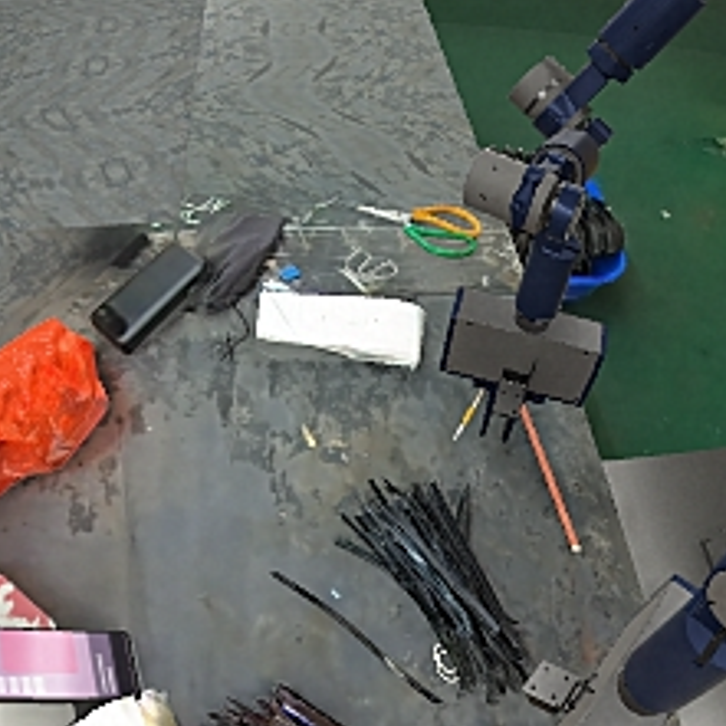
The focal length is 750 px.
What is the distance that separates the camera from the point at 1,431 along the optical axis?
0.733 m

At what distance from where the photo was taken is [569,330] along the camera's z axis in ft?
2.336

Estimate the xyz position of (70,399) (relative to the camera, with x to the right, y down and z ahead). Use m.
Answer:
(-0.332, 0.041, 0.813)

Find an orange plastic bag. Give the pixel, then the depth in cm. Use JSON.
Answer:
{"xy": [37, 428], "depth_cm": 77.3}

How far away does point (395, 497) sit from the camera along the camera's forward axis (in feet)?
2.604

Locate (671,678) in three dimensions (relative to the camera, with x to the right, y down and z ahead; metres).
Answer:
(0.146, 0.152, 0.318)

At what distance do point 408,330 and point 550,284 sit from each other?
11.56 inches

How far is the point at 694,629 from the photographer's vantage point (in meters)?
0.302

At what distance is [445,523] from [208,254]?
1.505ft

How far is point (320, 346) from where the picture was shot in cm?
89.9

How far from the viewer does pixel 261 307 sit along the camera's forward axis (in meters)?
0.934

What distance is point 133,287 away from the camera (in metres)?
0.929

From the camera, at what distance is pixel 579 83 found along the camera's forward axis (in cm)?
79.6
